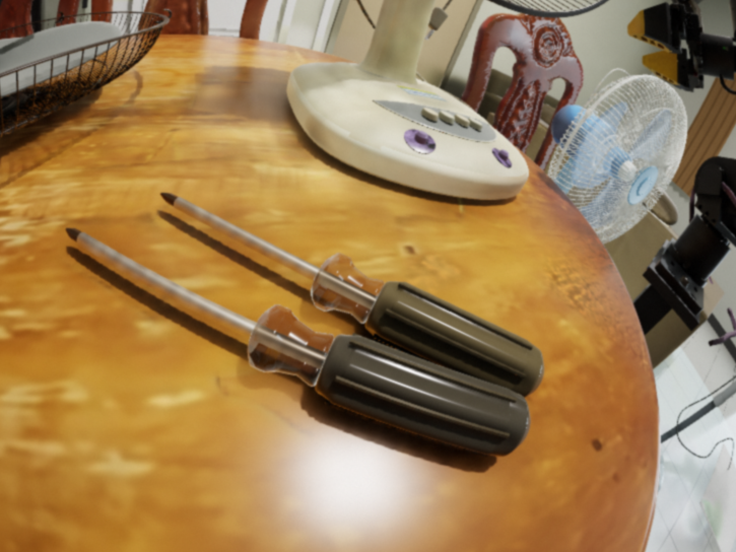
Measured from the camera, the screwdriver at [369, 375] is 3.9 in away.
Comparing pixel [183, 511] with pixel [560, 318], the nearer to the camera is pixel [183, 511].
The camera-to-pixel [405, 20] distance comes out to 10.3 in.
